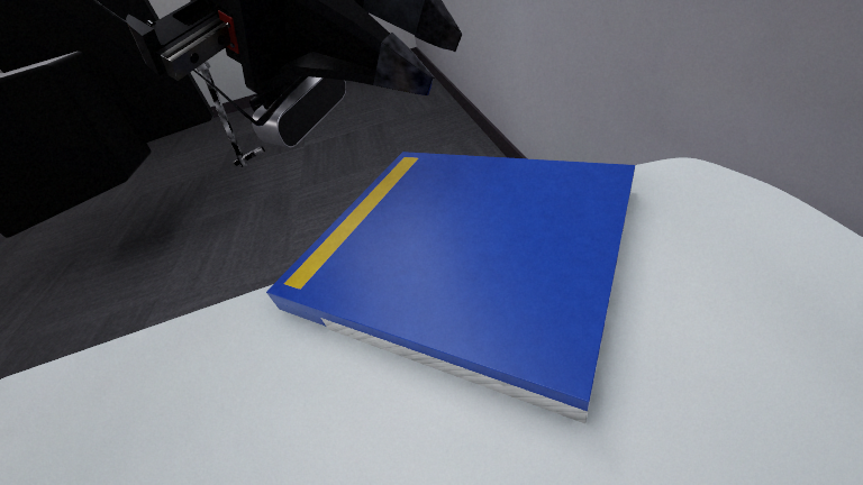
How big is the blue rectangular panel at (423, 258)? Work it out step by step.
Real size ≈ 12.4 cm
Edge pixels: (318, 238), (611, 294)
Apparent size = √((611 - 318)² + (294 - 238)²) = 298 px
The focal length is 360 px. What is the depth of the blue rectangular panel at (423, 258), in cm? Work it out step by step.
Distance = focal length × real size / apparent size = 360 × 12.4 / 298 = 15.0 cm
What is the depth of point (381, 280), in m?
0.143
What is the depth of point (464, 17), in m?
1.545
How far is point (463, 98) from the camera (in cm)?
193.7
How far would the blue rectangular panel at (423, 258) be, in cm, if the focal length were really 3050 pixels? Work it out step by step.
Distance = focal length × real size / apparent size = 3050 × 12.4 / 298 = 126.9 cm
